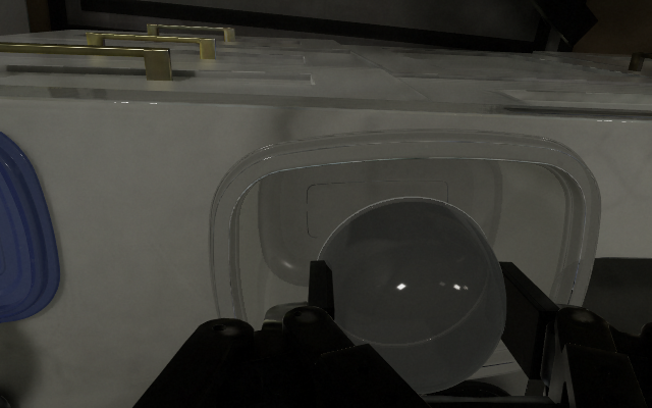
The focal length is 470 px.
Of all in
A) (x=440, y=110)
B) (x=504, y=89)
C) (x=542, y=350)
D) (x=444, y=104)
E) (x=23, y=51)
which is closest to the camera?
(x=542, y=350)

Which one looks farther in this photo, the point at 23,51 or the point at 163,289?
the point at 23,51

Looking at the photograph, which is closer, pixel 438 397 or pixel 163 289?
pixel 438 397

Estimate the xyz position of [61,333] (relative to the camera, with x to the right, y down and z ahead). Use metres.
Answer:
(-0.155, 0.075, 0.276)

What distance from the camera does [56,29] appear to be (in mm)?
1063

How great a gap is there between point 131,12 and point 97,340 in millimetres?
980

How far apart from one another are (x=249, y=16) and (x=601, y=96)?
84.2cm

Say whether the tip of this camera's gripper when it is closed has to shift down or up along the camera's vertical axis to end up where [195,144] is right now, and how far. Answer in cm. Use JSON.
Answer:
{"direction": "up", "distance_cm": 6.0}

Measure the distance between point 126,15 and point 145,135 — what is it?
3.214 ft

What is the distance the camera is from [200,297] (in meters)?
0.274

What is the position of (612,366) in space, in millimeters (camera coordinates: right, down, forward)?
(57, 32, 94)

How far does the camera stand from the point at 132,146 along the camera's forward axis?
240 millimetres

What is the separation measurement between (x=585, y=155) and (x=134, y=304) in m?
0.267

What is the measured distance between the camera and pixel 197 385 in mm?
92

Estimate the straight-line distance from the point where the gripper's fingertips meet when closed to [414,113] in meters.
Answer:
0.108

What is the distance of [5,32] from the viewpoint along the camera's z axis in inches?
33.57

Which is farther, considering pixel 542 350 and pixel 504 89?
pixel 504 89

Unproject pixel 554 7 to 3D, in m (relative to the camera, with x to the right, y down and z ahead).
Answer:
(0.475, -0.408, 0.982)

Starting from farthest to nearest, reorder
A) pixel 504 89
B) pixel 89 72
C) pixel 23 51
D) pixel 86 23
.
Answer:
1. pixel 86 23
2. pixel 504 89
3. pixel 89 72
4. pixel 23 51

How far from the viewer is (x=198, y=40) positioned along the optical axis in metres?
0.573

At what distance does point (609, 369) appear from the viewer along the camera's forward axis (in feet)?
0.305

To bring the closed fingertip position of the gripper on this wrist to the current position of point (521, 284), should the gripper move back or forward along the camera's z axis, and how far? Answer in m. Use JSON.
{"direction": "back", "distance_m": 0.025}

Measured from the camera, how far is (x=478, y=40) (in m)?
1.138

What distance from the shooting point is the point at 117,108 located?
0.232 m

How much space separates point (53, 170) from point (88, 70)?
19.2 cm

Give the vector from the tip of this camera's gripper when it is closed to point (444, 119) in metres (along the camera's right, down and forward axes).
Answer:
(0.033, -0.073, 0.078)

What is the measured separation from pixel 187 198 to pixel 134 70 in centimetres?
20.4
